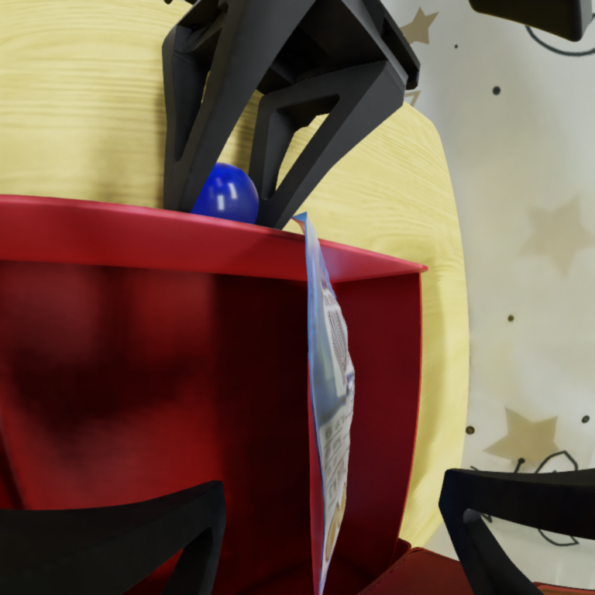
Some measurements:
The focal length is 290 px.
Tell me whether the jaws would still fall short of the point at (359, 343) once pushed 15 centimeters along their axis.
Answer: nope
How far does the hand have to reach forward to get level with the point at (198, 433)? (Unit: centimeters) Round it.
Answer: 5 centimeters.
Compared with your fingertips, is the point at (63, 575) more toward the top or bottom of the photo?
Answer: The point at (63, 575) is nearer the bottom of the photo than the fingertips.
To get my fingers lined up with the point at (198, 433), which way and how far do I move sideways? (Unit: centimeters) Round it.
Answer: Around 6 centimeters left.
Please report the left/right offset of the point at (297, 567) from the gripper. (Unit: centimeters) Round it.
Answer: Around 1 centimeter left.
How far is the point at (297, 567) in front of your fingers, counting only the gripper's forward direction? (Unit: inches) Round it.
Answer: Roughly 3 inches ahead of the tips.
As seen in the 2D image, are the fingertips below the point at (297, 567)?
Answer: Nope.
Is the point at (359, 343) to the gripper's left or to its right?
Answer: Right.
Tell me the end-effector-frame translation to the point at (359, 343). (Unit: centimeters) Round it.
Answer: It's 2 centimeters right, 4 centimeters up and 9 centimeters forward.
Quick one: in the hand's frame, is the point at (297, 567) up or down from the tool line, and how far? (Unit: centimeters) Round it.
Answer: It's 13 centimeters down.
